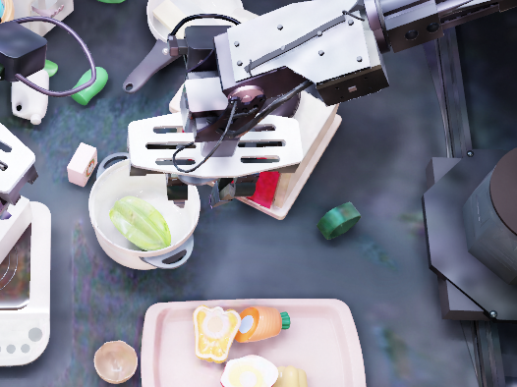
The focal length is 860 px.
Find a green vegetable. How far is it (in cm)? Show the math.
Position in the image: (135, 221)
Endpoints: (127, 238), (157, 209)
Span in the image = √((157 - 127)² + (238 - 209)²) = 42 px
True span ≈ 4.6 cm
Distance from the camera = focal length · true span / span in the image = 860 · 4.6 / 42 = 94.2 cm
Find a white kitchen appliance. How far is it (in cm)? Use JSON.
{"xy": [8, 323], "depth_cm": 87.2}
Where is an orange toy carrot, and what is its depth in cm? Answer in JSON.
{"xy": [269, 326], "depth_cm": 87.1}
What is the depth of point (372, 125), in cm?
101.4
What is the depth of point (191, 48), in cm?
73.7
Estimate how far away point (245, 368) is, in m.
0.86
